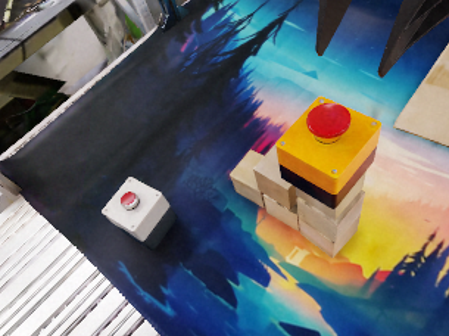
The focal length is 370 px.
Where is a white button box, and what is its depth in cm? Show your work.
Position in the image: (140, 205)
Endpoints: (116, 193), (167, 231)
Size in the image = sqrt((167 - 116)^2 + (231 - 193)^2) = 64 px
Real size ≈ 10.6 cm
Distance = focal length * real size / size in the image = 370 * 10.6 / 64 = 61.3 cm
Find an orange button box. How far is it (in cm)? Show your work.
Position in the image: (340, 143)
Endpoints: (297, 186), (357, 112)
Size in the image = sqrt((357 - 297)^2 + (186 - 112)^2) = 95 px
Real size ≈ 9.6 cm
Distance = focal length * real size / size in the image = 370 * 9.6 / 95 = 37.4 cm
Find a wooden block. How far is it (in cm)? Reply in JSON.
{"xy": [352, 210], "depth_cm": 44.8}
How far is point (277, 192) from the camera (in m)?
0.504
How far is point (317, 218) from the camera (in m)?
0.464
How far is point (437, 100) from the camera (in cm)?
61.5
